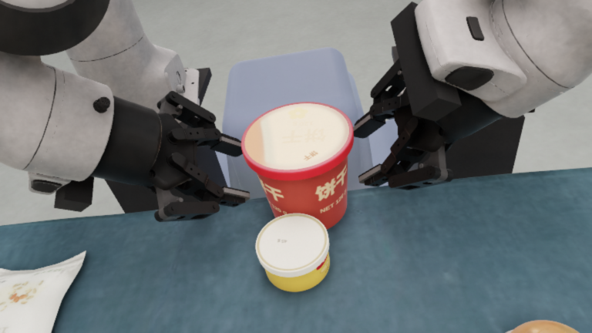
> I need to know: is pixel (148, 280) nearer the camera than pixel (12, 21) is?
No.
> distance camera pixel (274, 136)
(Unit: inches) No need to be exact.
18
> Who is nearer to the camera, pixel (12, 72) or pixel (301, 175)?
pixel (12, 72)
